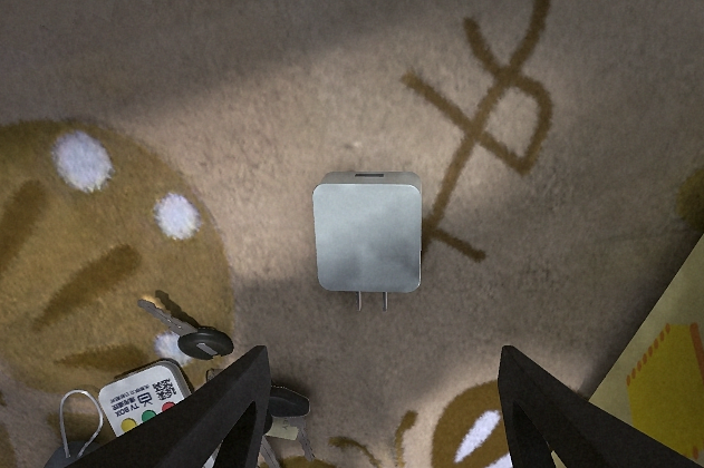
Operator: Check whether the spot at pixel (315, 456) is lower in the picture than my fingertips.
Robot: Yes
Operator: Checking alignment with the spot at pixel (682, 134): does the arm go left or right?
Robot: Right
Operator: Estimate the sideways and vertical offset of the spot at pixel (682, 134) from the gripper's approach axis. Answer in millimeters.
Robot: 132 millimeters to the right; 39 millimeters up
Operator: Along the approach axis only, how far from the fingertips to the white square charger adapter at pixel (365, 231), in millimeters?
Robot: 78 millimeters
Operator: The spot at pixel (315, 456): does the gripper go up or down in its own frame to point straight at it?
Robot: Down
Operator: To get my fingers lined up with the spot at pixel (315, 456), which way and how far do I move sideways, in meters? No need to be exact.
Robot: 0.04 meters to the left
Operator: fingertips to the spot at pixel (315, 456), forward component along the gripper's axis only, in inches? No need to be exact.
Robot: 4 inches
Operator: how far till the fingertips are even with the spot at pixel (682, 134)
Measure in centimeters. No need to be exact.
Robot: 10 centimeters
